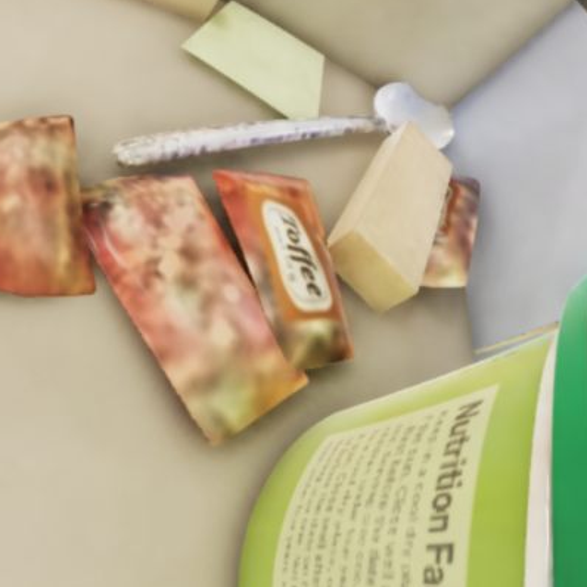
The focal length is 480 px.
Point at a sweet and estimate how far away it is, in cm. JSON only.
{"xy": [266, 204], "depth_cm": 11.5}
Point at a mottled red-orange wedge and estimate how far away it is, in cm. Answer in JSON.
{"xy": [3, 213], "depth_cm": 8.1}
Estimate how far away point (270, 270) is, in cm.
10.8
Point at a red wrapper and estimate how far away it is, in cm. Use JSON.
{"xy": [207, 329], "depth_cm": 9.4}
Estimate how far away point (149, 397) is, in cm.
9.0
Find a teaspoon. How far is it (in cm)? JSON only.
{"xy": [437, 124], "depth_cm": 19.8}
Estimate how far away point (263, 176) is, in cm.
12.5
